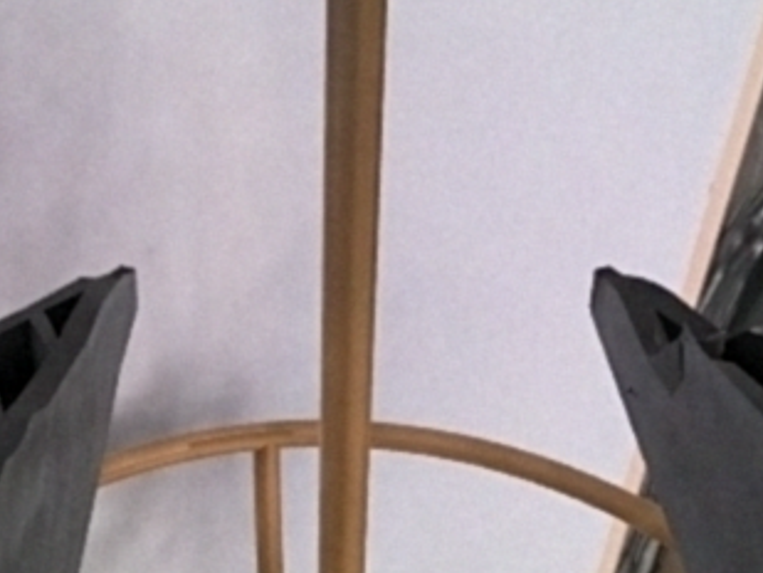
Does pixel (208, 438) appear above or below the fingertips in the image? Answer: below
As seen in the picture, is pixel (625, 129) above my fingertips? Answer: yes
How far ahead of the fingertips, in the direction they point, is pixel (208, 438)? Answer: 7.5 cm
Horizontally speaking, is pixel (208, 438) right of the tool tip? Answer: no
